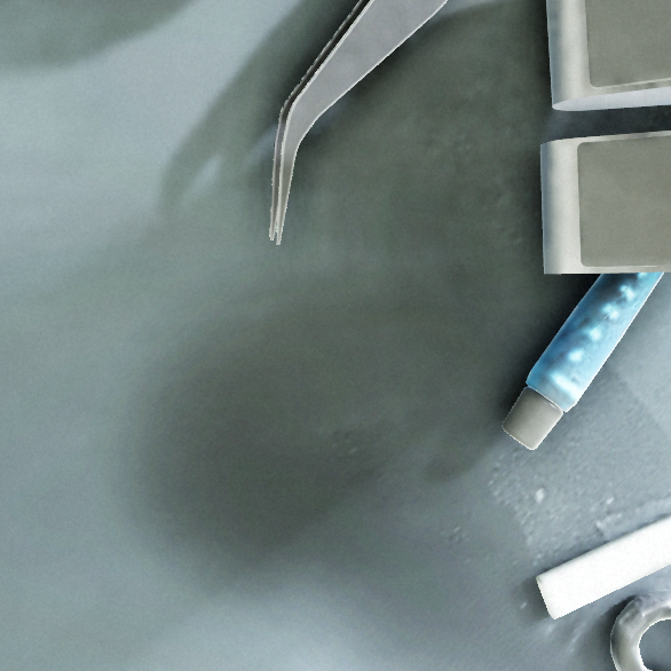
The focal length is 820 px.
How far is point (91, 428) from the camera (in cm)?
13.3
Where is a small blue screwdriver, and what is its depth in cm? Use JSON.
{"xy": [571, 347], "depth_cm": 14.9}
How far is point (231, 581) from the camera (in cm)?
14.6
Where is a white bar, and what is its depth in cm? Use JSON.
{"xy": [641, 558], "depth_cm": 16.9}
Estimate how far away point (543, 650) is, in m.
0.170
